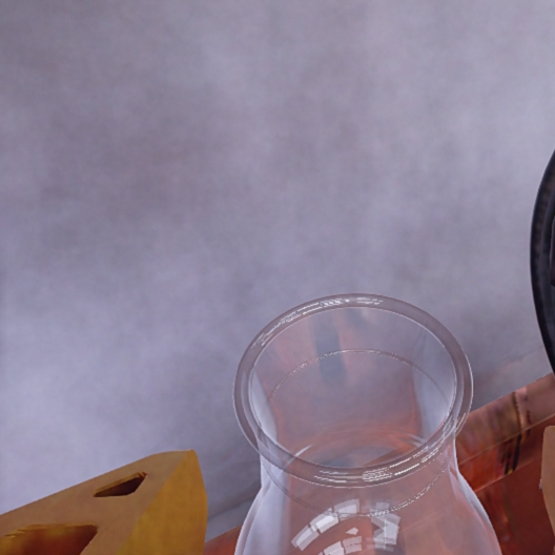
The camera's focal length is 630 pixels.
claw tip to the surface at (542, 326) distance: 6.1 cm
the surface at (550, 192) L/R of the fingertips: Right
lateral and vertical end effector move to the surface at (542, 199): 3.6 cm right and 2.5 cm up
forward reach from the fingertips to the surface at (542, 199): 4.3 cm
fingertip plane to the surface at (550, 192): 4.2 cm
